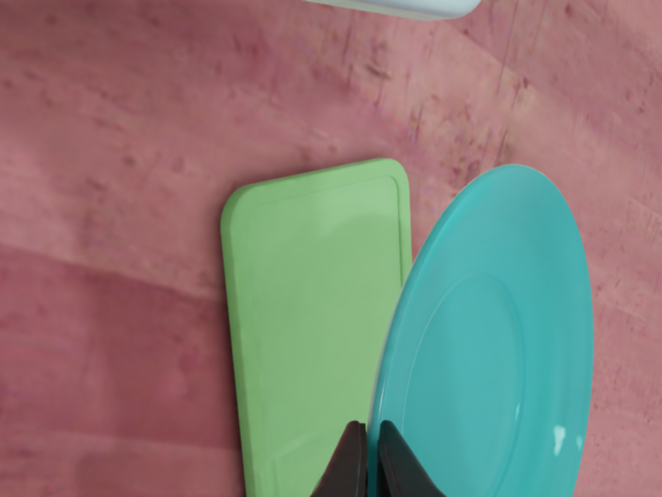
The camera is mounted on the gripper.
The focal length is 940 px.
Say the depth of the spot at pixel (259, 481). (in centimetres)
31.6 centimetres
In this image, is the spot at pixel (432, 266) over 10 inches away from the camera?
no
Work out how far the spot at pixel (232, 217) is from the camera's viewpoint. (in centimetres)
29.5 centimetres
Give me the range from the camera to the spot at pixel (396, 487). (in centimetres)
12.9 centimetres
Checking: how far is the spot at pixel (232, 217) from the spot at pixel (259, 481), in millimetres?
91 millimetres
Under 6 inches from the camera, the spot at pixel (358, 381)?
no
